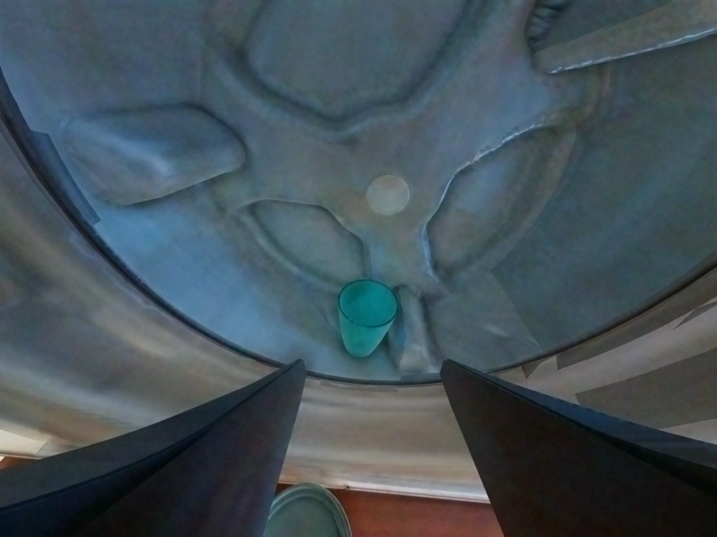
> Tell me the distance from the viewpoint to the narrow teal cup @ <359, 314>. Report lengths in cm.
approximately 17.1 centimeters
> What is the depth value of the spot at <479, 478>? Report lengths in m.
approximately 0.153 meters
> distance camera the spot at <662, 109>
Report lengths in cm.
approximately 8.2 centimeters
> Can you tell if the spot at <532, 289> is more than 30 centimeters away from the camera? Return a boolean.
false
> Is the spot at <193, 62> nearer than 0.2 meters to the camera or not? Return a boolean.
true
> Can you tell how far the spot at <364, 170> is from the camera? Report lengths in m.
approximately 0.128 meters
